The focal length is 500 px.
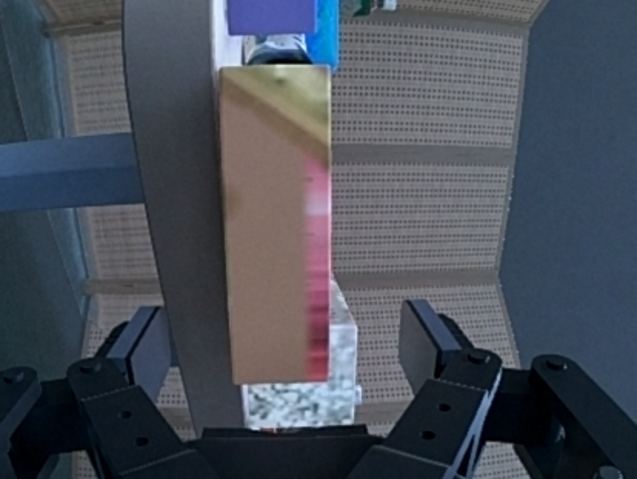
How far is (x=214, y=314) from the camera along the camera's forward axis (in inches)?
6.74

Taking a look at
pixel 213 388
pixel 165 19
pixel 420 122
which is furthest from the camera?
pixel 420 122

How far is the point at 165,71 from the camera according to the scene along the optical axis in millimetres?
121

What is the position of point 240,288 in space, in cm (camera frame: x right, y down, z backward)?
(-2.1, 1.4, -13.6)

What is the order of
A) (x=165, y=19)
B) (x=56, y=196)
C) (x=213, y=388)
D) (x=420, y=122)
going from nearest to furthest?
1. (x=165, y=19)
2. (x=213, y=388)
3. (x=56, y=196)
4. (x=420, y=122)

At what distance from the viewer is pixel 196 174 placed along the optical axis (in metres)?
0.139

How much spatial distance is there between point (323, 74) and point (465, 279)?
6.510 feet

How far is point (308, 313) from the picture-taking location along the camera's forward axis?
14.0 cm

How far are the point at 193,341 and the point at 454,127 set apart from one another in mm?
1732

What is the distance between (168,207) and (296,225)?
0.040m

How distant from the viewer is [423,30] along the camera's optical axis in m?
1.592

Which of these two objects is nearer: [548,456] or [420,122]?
[548,456]

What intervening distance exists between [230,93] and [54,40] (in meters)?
1.719

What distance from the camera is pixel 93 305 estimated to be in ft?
5.944

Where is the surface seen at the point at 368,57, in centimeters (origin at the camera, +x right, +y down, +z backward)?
(17.6, -61.6, -161.9)

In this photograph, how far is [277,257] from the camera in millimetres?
135

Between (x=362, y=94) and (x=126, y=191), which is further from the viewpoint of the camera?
(x=362, y=94)

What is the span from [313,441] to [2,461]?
0.203 feet

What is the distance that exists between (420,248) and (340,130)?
57.1cm

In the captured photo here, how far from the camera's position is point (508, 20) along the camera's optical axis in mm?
1574

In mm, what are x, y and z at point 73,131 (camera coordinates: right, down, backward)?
(-872, -395, -1609)

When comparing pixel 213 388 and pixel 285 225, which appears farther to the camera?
pixel 213 388

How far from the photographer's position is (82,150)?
481 millimetres
